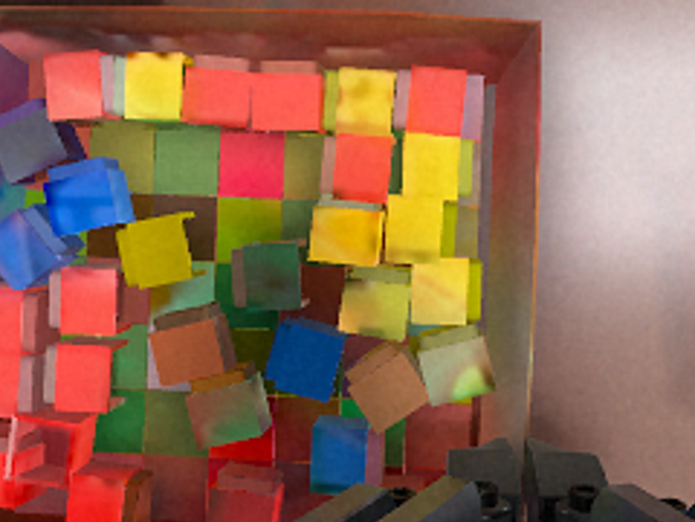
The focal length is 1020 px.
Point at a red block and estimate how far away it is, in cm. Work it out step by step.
Pixel: (209, 88)
Edges: (182, 87), (251, 94)
Apparent span = √((251 − 182)² + (94 − 87)²) = 69 px
Actual span ≈ 1.6 cm
Distance = focal length × actual span ÷ apparent span = 1020 × 1.6 ÷ 69 = 23.7 cm
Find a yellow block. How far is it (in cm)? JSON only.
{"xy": [444, 166], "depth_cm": 22.7}
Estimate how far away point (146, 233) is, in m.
0.230
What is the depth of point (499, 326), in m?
0.244
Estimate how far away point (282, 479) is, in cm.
24.2
